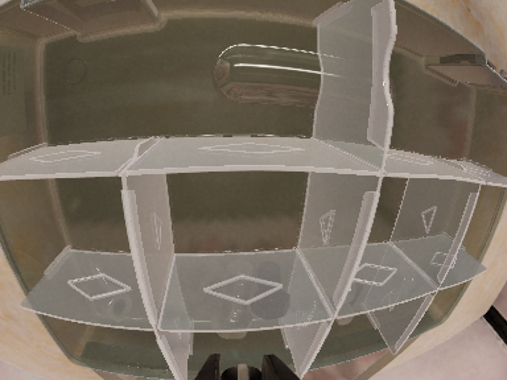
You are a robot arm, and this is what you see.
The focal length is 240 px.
- What would it take, sideways and vertically, for the arm to point at the grey clear compartment container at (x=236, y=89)? Roughly is fine.
- Jog 0 centimeters left and 12 centimeters up.
- Would the hand remain short of the grey clear compartment container following a 5 centimeters forward move along its axis? (yes/no)
- no
